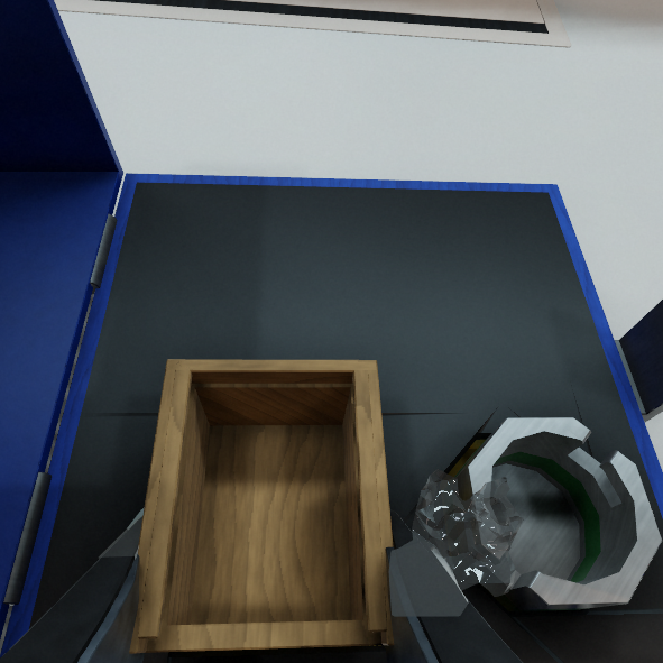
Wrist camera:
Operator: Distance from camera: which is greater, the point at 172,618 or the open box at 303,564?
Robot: the open box at 303,564
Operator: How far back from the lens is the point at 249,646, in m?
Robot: 0.090 m
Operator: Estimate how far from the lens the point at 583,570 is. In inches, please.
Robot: 5.1 in
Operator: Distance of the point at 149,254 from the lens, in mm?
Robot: 174 mm
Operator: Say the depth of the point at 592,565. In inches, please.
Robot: 5.0 in
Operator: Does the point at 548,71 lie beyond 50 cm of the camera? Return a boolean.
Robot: false
